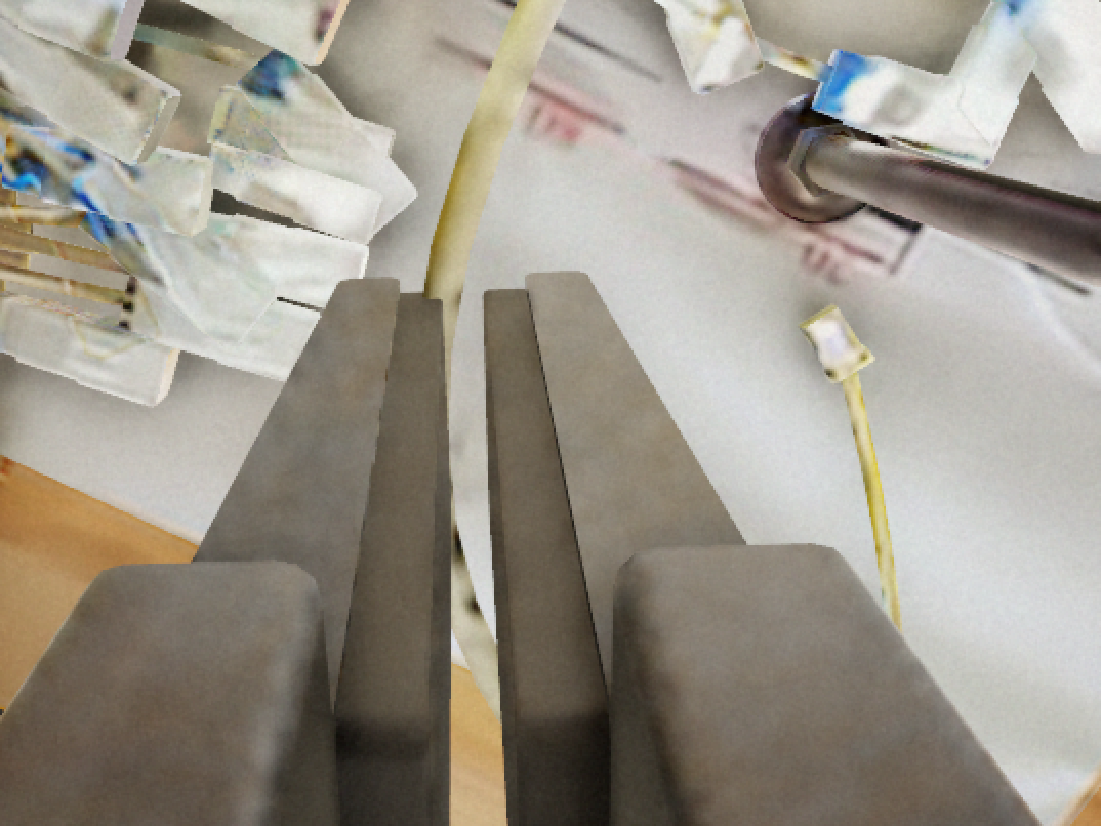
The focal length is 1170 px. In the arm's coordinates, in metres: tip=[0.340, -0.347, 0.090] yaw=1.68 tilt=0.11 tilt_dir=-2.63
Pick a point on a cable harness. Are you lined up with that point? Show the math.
Cable harness: pixel (103, 1)
Going straight down, the gripper lands at: (490, 203)
Gap right in the picture ≈ -0.051 m
Gap up in the picture ≈ 0.033 m
Picture right, in the arm's axes = (cos(yaw), sin(yaw)) = (cos(1.68), sin(1.68)) = (-0.109, 0.994)
Picture up, in the arm's axes = (-sin(yaw), cos(yaw)) = (-0.994, -0.109)
Move = gap right * picture right + gap up * picture up = -0.051 * (-0.109, 0.994) + 0.033 * (-0.994, -0.109) = (-0.027, -0.054) m
Target = tip + move = (0.340, -0.347) + (-0.027, -0.054) = (0.313, -0.401) m
Length of the move = sqrt((-0.027)^2 + (-0.054)^2) = 0.060 m
Lined up (within 0.02 m)? 0.060 >= 0.02, so no
